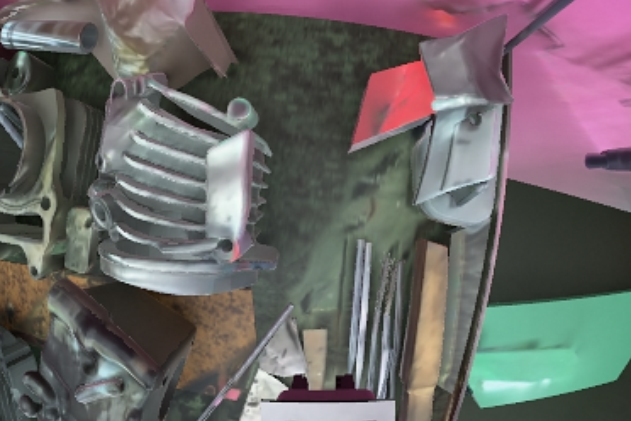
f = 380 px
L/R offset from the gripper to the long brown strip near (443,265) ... right 7.9cm
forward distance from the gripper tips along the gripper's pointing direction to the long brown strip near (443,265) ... 8.7cm
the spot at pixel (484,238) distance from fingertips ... 15.4cm
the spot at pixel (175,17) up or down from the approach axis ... up
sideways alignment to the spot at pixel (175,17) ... left 7.7cm
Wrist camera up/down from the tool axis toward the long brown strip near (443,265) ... up
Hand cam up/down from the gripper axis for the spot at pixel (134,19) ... up
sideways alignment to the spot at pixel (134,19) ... left 10.9cm
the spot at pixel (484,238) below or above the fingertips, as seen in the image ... above
